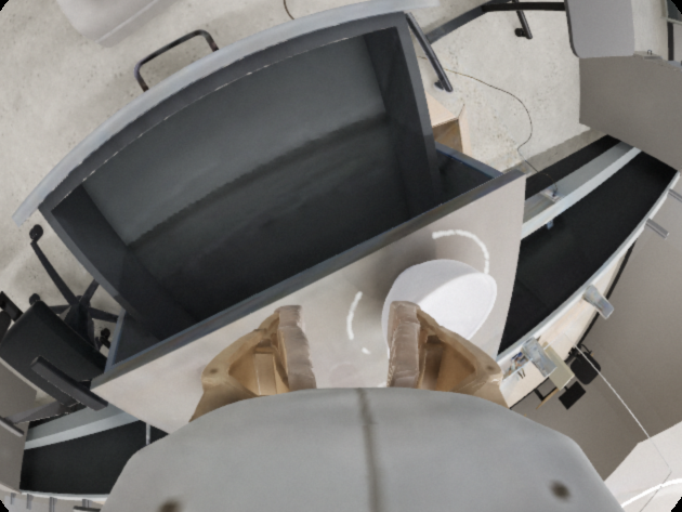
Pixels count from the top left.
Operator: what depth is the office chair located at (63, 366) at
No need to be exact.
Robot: 62 cm.
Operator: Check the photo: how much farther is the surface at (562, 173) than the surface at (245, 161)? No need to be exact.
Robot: 94 cm.
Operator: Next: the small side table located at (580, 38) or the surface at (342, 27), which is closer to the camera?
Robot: The surface at (342, 27).
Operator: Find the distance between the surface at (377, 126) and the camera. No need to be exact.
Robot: 43 cm.
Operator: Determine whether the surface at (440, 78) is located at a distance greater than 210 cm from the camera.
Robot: Nope.
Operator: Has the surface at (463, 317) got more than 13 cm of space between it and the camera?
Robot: Yep.
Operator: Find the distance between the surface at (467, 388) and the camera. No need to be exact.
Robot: 7 cm.
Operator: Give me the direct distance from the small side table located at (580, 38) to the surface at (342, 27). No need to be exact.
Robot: 68 cm.
